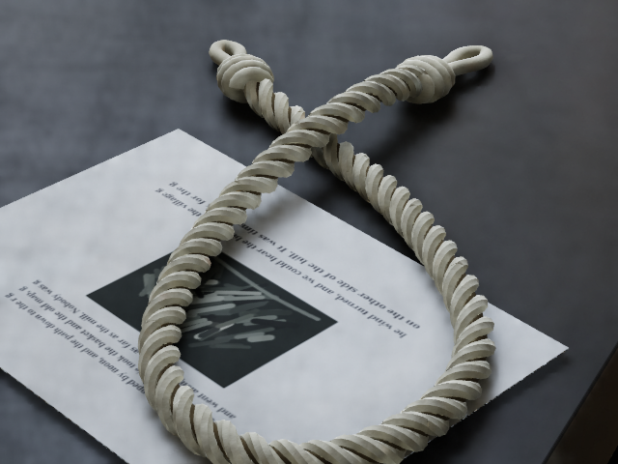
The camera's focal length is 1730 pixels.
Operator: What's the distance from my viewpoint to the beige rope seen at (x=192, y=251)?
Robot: 52.3cm.
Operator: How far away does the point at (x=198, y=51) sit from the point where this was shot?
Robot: 66.2cm.
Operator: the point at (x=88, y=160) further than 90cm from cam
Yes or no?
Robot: No.
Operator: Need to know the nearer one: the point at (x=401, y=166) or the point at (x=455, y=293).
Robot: The point at (x=455, y=293).
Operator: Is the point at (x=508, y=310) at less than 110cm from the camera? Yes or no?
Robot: Yes.
